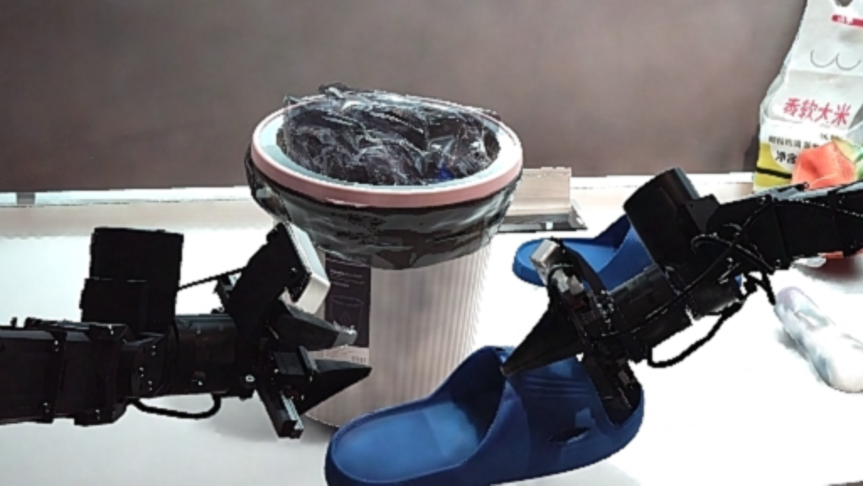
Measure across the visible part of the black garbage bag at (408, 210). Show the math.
True size ≈ 22.5 cm
Endpoints: (254, 199), (503, 218)
Size in pixels = √((503 − 254)² + (218 − 199)²) = 250 px
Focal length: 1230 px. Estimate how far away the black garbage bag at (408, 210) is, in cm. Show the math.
Depth = focal length × true size / size in pixels = 1230 × 22.5 / 250 = 110.7 cm
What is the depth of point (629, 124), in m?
1.755
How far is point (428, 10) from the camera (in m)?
1.610
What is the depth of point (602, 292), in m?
0.993
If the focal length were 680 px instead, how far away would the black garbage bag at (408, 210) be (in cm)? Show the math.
Depth = focal length × true size / size in pixels = 680 × 22.5 / 250 = 61.2 cm
